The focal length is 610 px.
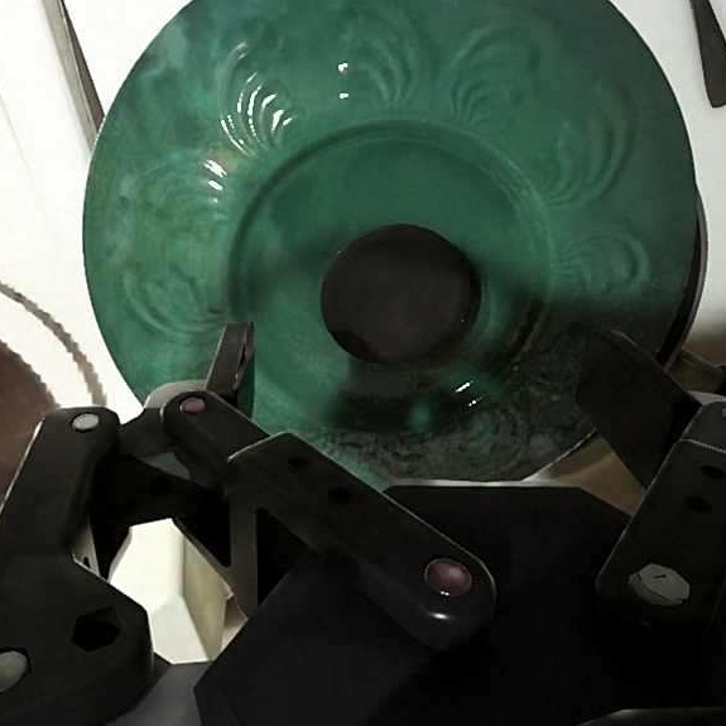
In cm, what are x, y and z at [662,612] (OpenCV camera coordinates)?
(3.3, 2.8, 7.5)

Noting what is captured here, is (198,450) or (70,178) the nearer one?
(198,450)

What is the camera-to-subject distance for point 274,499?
8.7 centimetres

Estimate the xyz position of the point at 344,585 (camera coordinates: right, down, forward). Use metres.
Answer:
(-0.003, 0.028, 0.082)

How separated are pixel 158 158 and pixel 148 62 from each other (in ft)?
0.108

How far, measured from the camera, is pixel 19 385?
14.34 inches

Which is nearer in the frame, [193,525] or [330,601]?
[330,601]

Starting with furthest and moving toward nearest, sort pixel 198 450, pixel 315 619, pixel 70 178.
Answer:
1. pixel 70 178
2. pixel 198 450
3. pixel 315 619

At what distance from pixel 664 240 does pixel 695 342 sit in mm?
201

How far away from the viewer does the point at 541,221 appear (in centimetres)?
22.4

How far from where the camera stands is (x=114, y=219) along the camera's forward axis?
8.70 inches

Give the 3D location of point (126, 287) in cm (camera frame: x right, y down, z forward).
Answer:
(-9.3, -3.0, 23.0)

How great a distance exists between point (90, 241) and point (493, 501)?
0.634ft

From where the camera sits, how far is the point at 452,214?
0.225m

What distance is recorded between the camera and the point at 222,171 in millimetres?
206

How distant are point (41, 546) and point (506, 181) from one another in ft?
0.627

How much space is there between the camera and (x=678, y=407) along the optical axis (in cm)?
12.9

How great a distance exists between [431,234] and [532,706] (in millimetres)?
158

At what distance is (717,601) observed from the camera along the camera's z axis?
3.08 inches

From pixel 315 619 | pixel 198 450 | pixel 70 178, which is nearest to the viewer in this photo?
pixel 315 619

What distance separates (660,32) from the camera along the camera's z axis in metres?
0.314

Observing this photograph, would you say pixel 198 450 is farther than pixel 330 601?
Yes
